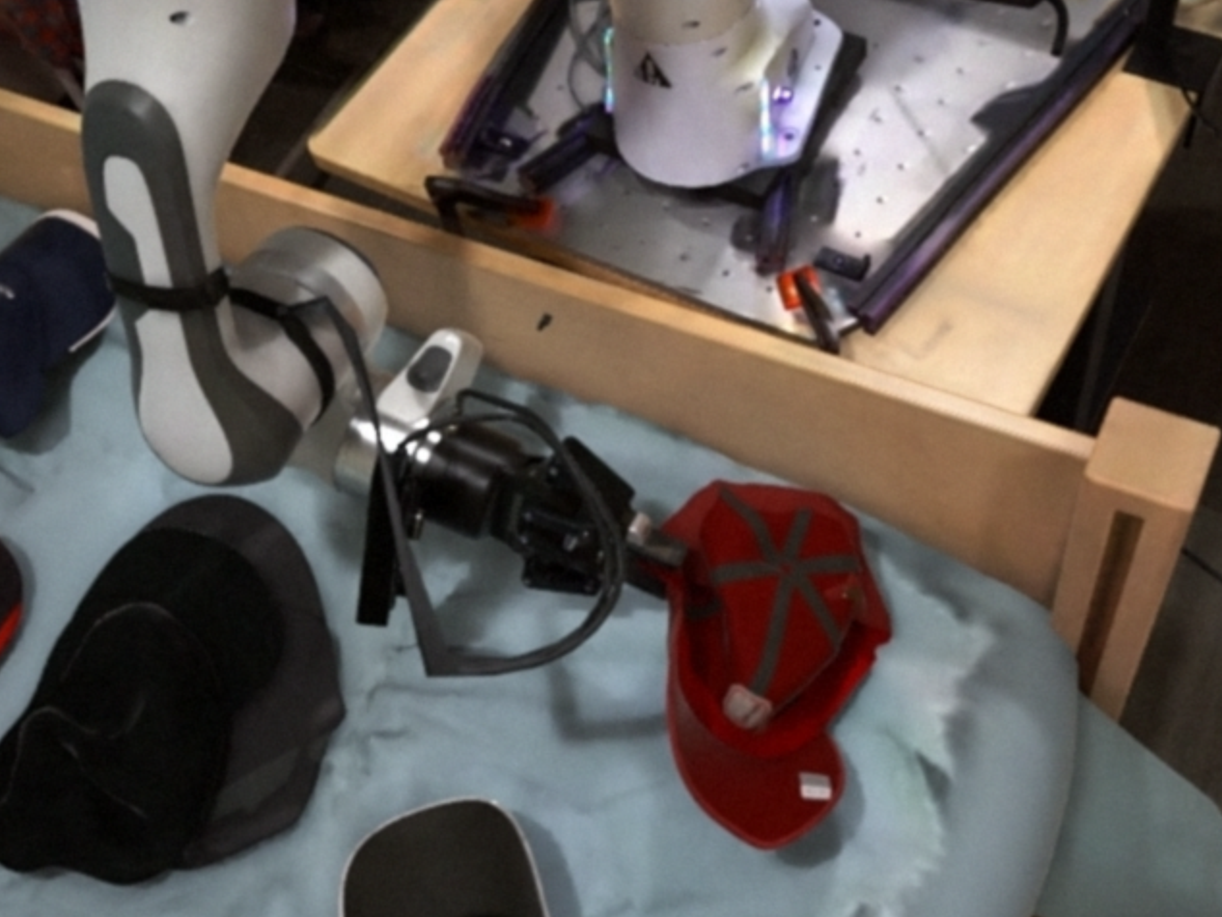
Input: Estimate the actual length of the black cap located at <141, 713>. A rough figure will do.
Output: Roughly 26 cm.
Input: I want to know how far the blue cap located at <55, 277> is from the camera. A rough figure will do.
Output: Roughly 126 cm.
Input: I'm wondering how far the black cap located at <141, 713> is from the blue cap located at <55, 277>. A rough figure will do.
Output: Roughly 42 cm.
